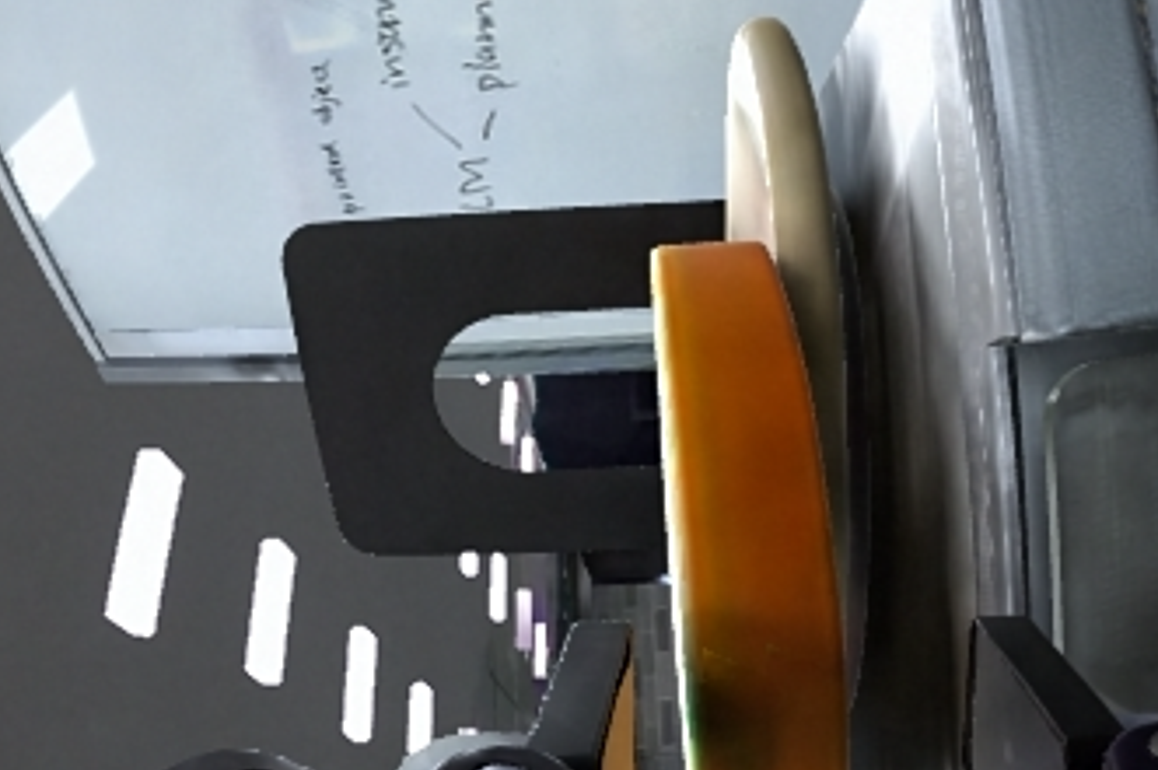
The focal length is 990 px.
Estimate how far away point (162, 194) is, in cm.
101.0
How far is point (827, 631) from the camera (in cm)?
11.7
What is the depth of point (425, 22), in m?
0.902
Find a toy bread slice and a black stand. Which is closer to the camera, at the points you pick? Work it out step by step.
Toy bread slice: at (764, 530), depth ≈ 12.2 cm
Black stand: at (369, 330), depth ≈ 28.6 cm
Compare the depths: 12.2 < 28.6
Answer: toy bread slice
